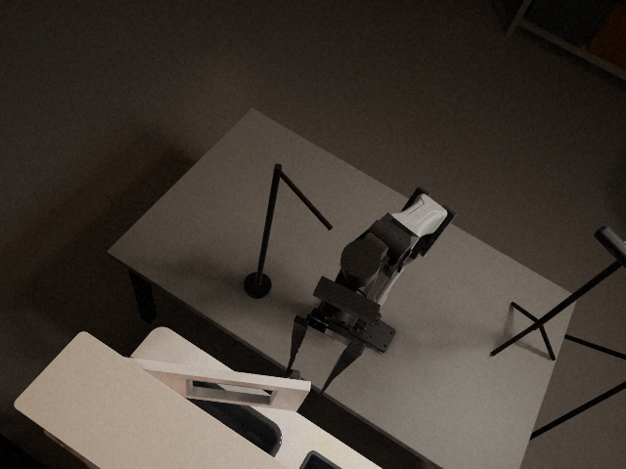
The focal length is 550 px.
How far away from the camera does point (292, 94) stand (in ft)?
7.814

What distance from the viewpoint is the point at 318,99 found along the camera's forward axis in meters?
2.392

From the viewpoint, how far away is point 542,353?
56.27 inches

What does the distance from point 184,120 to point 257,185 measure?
0.800 metres

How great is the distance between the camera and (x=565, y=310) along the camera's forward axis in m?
1.511

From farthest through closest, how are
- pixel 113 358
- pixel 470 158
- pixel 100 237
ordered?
1. pixel 470 158
2. pixel 100 237
3. pixel 113 358

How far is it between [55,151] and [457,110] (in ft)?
5.543

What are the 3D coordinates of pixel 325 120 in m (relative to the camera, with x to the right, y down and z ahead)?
(0.053, -0.485, 2.332)

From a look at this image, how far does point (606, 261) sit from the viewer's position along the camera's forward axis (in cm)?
218.5

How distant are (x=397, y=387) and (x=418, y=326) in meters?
0.174

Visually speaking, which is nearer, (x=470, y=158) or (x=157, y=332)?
(x=157, y=332)

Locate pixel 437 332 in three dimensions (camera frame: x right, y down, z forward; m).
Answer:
(0.323, 0.254, 1.412)

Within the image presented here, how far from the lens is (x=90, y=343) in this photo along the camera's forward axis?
0.746 meters

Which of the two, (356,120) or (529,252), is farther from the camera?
(356,120)

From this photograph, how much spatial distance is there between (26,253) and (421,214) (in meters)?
1.407

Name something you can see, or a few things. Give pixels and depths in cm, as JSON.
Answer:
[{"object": "microwave door", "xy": [242, 387], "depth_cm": 78.7}]

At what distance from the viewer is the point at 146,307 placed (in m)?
1.642

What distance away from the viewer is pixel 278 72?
243.5 centimetres
